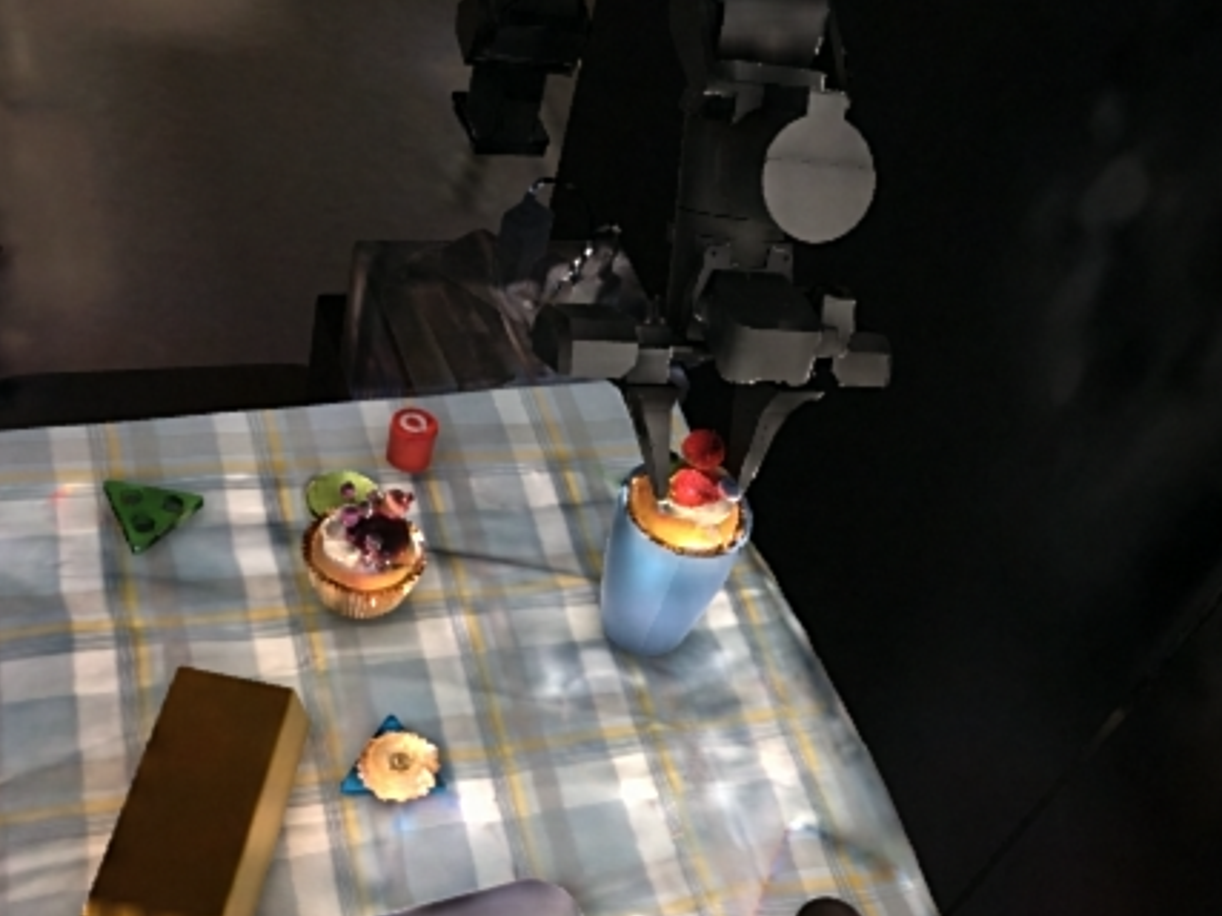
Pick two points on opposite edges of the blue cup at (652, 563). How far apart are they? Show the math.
Actual size ~ 6.9 cm
Opposite edges: (606, 548), (720, 586)
Size in pixels = sqrt((720 - 606)**2 + (586 - 548)**2) = 120 px
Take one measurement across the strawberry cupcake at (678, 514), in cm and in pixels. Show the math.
Actual size ~ 5.6 cm
Opposite edges: (648, 538), (729, 476)
Size in pixels = sqrt((729 - 648)**2 + (538 - 476)**2) = 102 px
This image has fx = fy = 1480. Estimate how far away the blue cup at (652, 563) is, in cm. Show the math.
Distance = focal length * actual size / size in pixels = 1480 * 6.9 / 120 = 85.1 cm
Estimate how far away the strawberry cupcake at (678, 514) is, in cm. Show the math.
Distance = focal length * actual size / size in pixels = 1480 * 5.6 / 102 = 81.3 cm
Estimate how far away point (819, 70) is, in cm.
74.7
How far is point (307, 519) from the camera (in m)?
0.88
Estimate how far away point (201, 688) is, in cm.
73.4
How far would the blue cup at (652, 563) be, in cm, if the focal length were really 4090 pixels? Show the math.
Distance = focal length * actual size / size in pixels = 4090 * 6.9 / 120 = 235.2 cm
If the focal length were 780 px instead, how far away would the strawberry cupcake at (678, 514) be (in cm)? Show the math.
Distance = focal length * actual size / size in pixels = 780 * 5.6 / 102 = 42.8 cm
